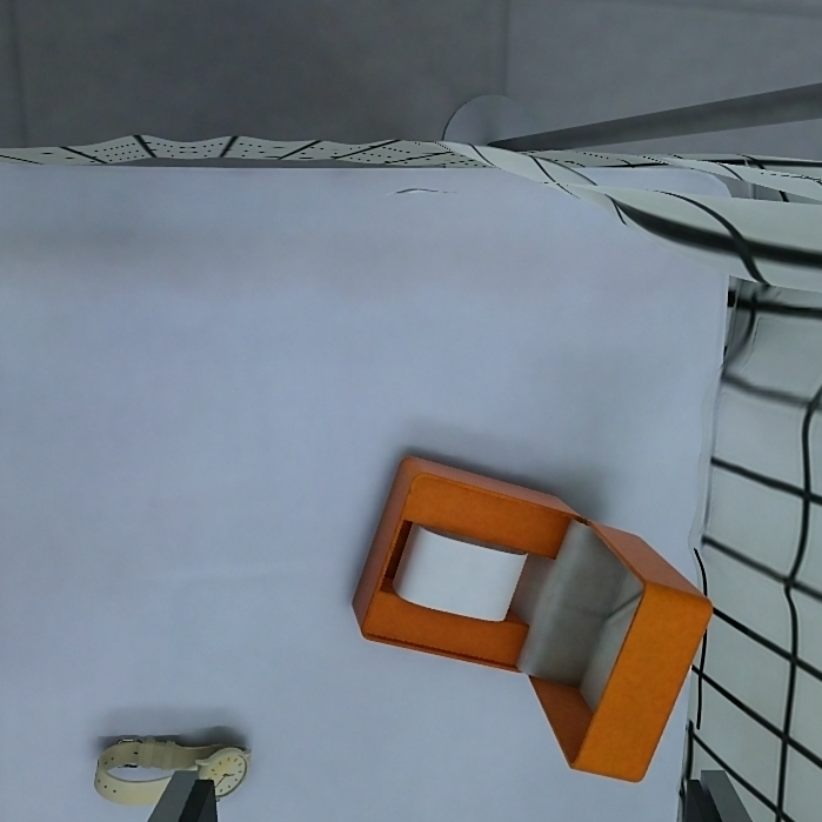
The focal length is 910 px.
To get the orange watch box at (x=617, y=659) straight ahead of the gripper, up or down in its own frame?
Down
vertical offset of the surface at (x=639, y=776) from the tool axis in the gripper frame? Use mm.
180 mm down
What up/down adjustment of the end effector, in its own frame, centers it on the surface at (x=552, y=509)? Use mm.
79 mm down
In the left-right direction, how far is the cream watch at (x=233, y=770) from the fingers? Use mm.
127 mm to the left
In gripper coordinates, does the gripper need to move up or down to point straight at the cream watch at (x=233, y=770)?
Down
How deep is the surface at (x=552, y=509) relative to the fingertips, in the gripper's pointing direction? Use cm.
Roughly 35.5 cm
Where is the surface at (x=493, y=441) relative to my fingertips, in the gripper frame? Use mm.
25 mm to the right, 49 mm down, 390 mm forward
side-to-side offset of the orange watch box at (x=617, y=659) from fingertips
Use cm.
8.0 cm to the right
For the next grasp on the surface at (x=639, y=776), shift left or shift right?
Right
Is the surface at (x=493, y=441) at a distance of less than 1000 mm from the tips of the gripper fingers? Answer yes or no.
Yes
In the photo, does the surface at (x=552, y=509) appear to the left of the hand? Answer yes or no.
No
